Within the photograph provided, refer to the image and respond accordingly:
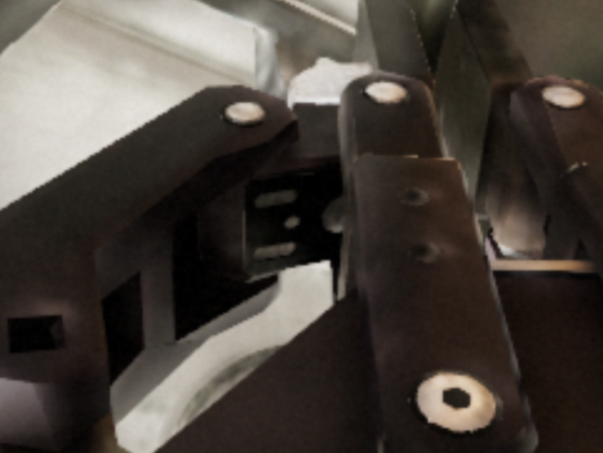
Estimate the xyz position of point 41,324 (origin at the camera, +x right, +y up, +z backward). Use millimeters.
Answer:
(-23, -9, -90)

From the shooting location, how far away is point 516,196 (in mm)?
132

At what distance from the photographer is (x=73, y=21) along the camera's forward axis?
9.43 inches

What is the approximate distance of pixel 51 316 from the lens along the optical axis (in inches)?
3.52

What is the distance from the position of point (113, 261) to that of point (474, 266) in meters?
0.036

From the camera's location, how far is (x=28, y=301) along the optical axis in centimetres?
9.0

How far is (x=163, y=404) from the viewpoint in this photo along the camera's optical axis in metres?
0.350

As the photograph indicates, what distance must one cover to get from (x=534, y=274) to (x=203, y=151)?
0.124ft

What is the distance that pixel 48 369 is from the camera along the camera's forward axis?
0.084 m

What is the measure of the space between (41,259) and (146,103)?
0.195 meters

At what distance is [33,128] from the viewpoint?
274mm

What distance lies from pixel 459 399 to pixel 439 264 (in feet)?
0.055

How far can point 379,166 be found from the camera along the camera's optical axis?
4.13 inches

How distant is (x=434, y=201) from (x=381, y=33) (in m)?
0.054

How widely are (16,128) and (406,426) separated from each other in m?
0.217

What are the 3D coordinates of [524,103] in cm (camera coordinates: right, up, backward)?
(2.8, 1.5, -12.8)

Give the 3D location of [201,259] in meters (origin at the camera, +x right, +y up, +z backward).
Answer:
(-0.013, -0.004, -0.133)

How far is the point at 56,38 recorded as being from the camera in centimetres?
25.7
